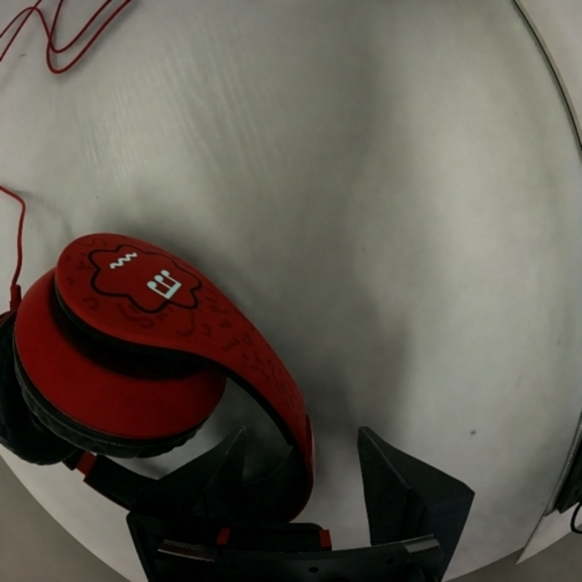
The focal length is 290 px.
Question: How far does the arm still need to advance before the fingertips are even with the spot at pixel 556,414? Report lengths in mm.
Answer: roughly 7 mm

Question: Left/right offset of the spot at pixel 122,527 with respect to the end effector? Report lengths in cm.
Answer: left 20 cm

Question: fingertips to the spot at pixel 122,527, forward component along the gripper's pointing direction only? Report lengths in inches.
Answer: roughly 4 in

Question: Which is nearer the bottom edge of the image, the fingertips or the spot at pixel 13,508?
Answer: the spot at pixel 13,508

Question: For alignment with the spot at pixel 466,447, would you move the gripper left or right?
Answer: right

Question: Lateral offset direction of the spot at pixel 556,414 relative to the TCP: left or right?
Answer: right

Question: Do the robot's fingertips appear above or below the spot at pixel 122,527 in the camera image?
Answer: above

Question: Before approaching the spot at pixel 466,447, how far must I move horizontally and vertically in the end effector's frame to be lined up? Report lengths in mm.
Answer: right 118 mm, down 21 mm

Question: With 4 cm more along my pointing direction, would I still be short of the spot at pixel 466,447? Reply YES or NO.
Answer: NO

